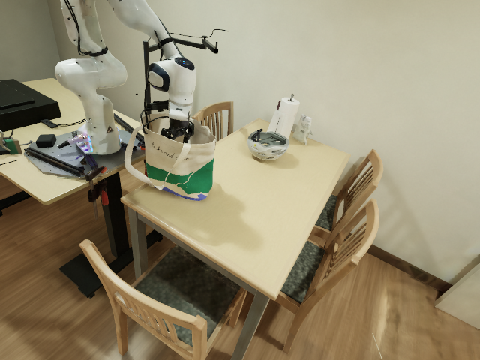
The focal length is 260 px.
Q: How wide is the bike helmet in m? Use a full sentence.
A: The width of the bike helmet is 0.24 meters.
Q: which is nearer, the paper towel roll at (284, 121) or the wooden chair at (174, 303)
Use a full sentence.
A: In this photo, of the paper towel roll at (284, 121) and the wooden chair at (174, 303), the one closer to the camera is the wooden chair.
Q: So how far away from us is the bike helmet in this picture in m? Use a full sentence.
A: The camera is separated from the bike helmet by 1.49 meters.
